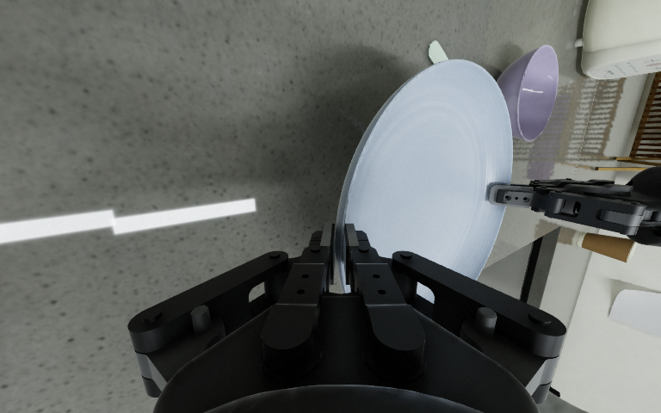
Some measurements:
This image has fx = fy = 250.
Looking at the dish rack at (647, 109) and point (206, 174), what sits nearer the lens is point (206, 174).
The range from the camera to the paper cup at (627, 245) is 34.1 inches.
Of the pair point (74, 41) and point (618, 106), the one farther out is point (618, 106).
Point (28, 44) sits 5.5 inches from the camera.
